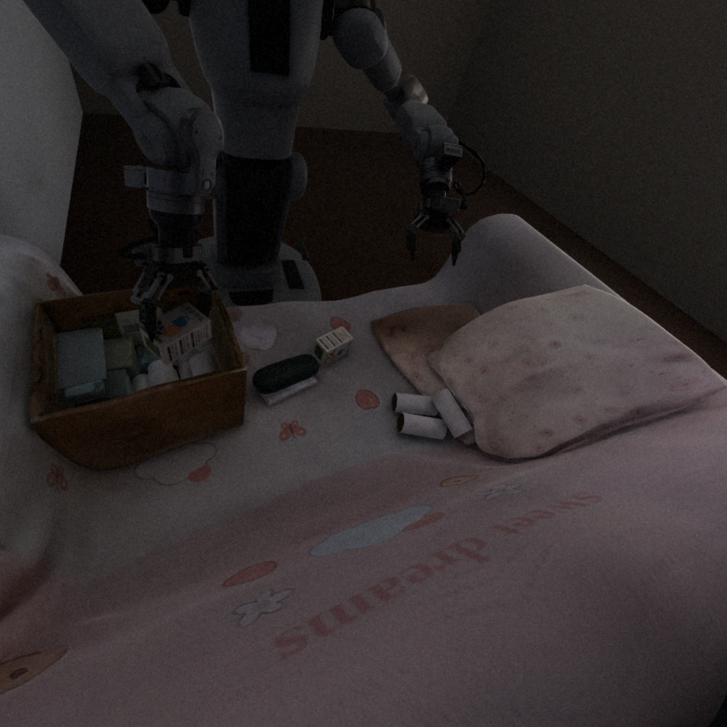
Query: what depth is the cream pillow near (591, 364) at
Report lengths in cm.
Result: 74.2 cm
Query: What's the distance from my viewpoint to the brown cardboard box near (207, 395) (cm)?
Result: 63.2 cm
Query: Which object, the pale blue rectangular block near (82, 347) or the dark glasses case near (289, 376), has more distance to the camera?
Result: the dark glasses case
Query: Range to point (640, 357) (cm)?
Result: 74.6 cm
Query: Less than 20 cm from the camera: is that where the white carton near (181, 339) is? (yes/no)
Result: no
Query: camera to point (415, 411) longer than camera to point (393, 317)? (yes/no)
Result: no
